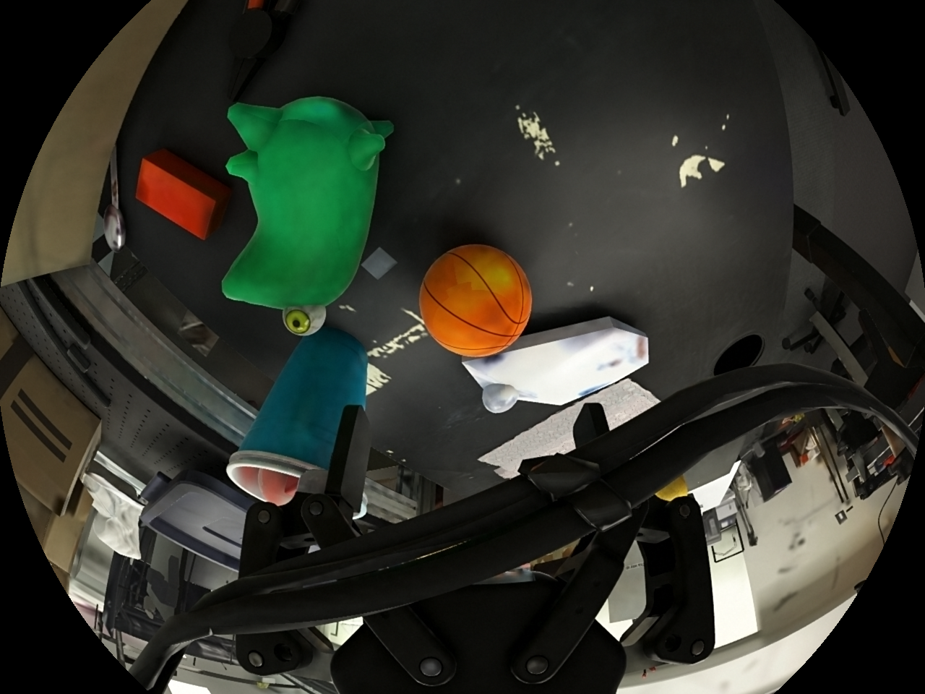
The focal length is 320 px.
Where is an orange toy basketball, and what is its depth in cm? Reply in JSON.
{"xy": [454, 310], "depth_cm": 15.2}
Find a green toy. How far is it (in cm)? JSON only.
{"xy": [291, 265], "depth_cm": 13.1}
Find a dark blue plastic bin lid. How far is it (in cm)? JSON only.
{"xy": [187, 523], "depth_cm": 27.4}
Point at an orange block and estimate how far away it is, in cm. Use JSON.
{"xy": [160, 171], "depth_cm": 11.5}
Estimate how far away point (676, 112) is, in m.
0.120
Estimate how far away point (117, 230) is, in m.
0.141
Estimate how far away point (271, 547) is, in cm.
7.3
